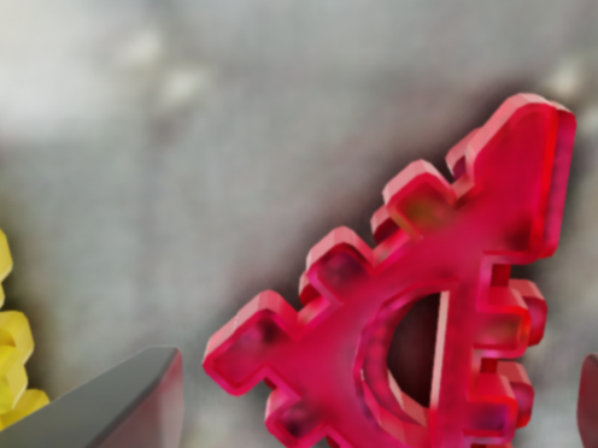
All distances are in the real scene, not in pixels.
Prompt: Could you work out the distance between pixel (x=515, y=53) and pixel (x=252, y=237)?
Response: About 45 millimetres.

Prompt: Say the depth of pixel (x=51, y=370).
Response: About 130 millimetres.

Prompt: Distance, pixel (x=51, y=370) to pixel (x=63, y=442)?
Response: About 58 millimetres.

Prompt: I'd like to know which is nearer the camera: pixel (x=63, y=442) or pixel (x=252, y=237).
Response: Pixel (x=63, y=442).

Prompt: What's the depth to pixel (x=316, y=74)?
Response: About 113 millimetres.

